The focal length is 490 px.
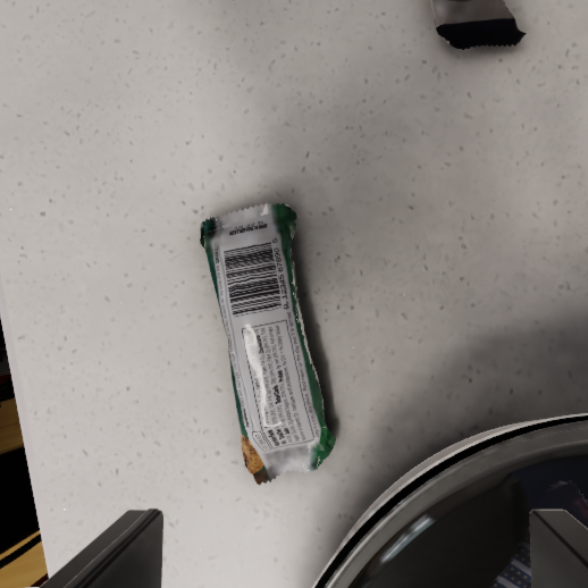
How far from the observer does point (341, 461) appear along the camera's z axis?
0.808ft

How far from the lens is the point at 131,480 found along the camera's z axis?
0.841 ft

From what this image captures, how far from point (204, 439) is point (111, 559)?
0.566 ft

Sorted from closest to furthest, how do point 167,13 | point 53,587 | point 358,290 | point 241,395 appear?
point 53,587
point 241,395
point 358,290
point 167,13

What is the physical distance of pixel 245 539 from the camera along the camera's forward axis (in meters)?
0.248

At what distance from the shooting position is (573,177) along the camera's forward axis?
0.804 feet

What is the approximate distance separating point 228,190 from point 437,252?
0.115 meters

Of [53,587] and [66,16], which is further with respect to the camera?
[66,16]

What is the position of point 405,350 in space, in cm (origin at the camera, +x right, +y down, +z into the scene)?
(5.8, 2.8, 24.7)

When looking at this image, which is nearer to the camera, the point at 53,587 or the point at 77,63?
the point at 53,587

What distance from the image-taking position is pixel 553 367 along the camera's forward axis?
0.782 ft

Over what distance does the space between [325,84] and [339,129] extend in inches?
1.06

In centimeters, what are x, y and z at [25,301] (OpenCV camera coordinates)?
(-13.6, 0.3, 27.0)

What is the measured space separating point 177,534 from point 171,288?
0.121m

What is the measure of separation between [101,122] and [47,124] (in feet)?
0.096

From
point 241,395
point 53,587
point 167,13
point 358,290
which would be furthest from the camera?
point 167,13

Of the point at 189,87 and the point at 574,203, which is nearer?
the point at 574,203

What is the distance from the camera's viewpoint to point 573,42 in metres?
0.251

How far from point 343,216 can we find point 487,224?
0.248 feet

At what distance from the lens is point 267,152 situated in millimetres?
263

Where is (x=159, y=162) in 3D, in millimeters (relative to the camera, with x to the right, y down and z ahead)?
(-70, -70, 269)

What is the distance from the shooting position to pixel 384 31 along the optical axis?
26.2 cm

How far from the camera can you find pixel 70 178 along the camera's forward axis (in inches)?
10.76
